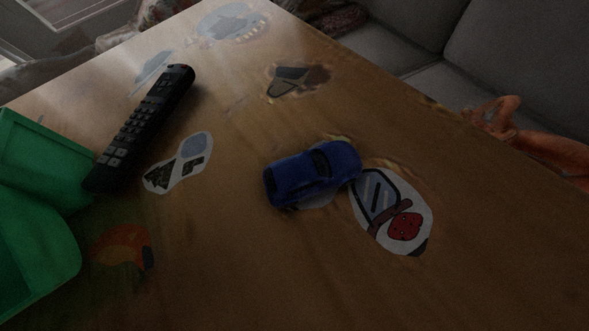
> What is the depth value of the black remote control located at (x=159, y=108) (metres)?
0.173
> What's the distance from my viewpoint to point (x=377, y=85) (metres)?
0.153
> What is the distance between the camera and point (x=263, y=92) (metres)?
0.178
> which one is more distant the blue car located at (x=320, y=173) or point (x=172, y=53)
point (x=172, y=53)
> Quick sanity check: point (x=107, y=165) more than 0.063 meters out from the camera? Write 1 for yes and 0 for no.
1
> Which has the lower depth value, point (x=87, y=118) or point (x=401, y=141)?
point (x=401, y=141)
